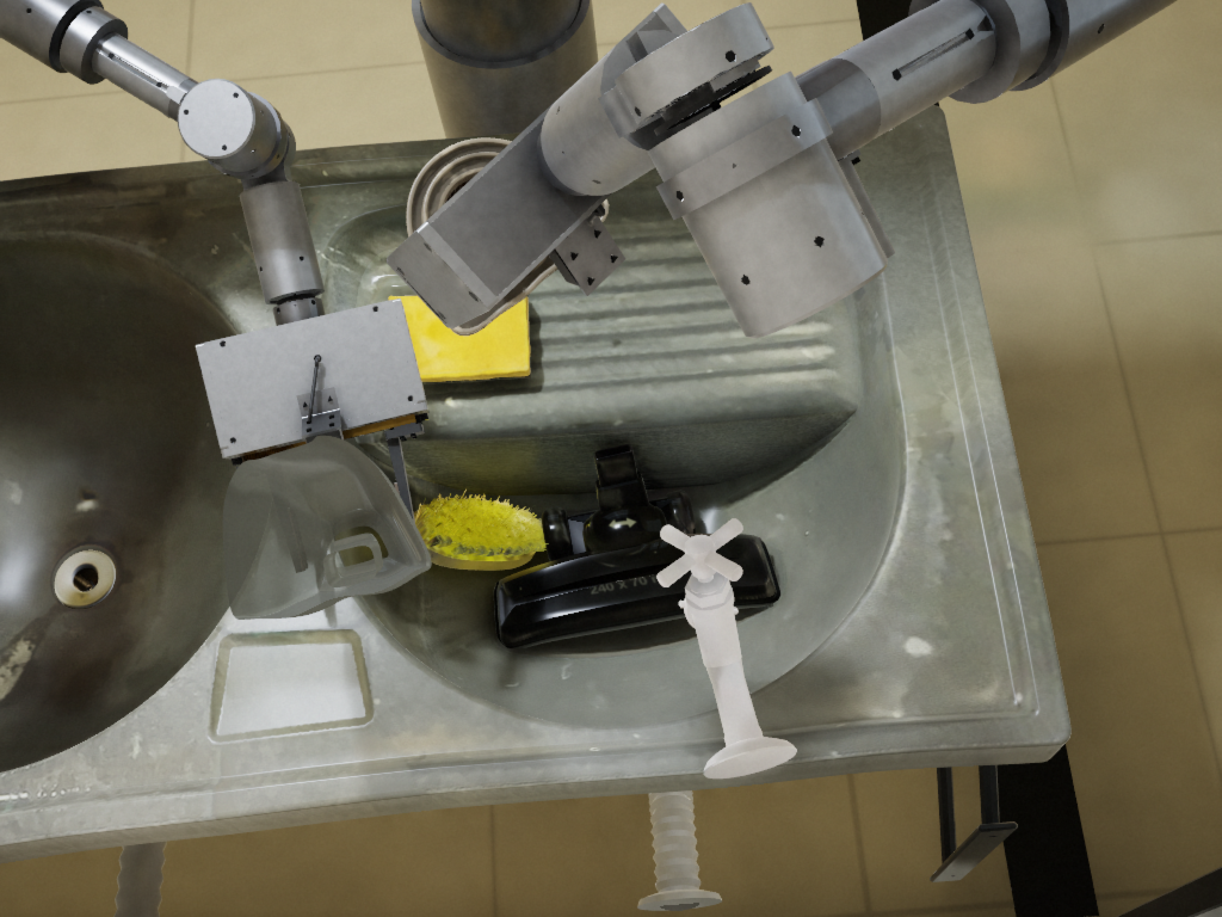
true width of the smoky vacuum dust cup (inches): 3.8
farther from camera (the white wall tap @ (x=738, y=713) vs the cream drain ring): cream drain ring
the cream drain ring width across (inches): 2.3
